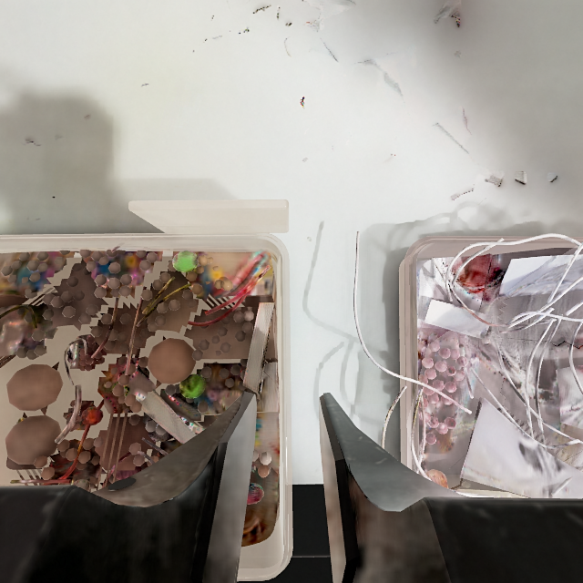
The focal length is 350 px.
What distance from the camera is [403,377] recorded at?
6.14 inches

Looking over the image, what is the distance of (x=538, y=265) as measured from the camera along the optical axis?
0.521ft

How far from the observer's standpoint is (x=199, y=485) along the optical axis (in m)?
0.075

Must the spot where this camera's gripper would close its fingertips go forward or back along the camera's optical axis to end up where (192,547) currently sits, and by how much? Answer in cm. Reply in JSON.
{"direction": "back", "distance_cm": 6.9}

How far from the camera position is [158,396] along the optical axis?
18.3cm

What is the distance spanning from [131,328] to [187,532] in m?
0.136

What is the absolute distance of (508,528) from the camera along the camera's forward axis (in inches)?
1.20

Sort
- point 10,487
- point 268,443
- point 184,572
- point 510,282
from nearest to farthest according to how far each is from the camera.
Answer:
point 10,487
point 184,572
point 510,282
point 268,443

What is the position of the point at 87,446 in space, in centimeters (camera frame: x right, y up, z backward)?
(-10.4, -8.0, -18.1)

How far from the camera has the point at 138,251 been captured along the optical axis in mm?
187

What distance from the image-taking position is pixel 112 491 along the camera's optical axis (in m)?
0.065

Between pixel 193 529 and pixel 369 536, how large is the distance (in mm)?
36

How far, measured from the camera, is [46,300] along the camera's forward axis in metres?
0.177

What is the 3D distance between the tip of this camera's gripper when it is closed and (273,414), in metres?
0.059

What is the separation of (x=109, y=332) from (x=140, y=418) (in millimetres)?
50

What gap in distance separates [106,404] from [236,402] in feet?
0.308

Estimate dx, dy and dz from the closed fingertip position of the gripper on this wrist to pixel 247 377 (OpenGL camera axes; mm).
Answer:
(-19, -3, -35)

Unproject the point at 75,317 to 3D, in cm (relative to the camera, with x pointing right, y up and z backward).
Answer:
(-11.0, -1.3, -17.9)

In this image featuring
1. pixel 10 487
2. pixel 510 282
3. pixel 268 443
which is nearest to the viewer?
pixel 10 487

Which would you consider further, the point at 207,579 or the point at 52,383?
the point at 52,383

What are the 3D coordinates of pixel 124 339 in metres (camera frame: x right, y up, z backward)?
(-0.086, -0.025, -0.182)

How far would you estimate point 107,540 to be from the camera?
0.131ft

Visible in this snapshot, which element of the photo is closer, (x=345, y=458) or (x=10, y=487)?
(x=10, y=487)

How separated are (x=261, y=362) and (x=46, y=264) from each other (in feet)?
0.401

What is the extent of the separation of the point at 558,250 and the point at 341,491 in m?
0.171

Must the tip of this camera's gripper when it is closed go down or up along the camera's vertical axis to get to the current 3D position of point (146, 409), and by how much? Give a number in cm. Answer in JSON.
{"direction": "down", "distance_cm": 2.1}

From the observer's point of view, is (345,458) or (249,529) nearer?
(345,458)
